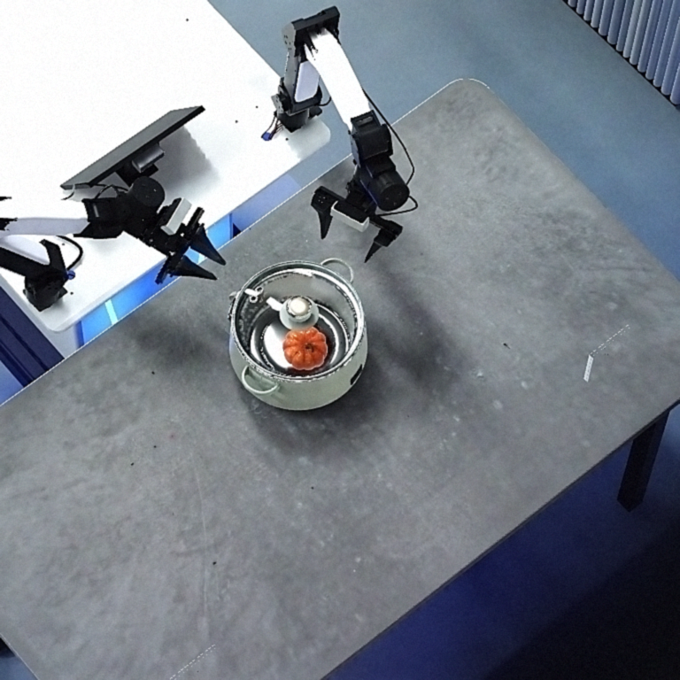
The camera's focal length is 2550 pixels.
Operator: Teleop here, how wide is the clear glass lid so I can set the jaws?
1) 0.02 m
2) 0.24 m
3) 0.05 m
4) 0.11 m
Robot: 2) 0.24 m
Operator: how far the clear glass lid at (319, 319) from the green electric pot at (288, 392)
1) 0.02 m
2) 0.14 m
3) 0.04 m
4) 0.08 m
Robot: 2) 0.14 m
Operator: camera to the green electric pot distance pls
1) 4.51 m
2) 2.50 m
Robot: 1) 4.51 m
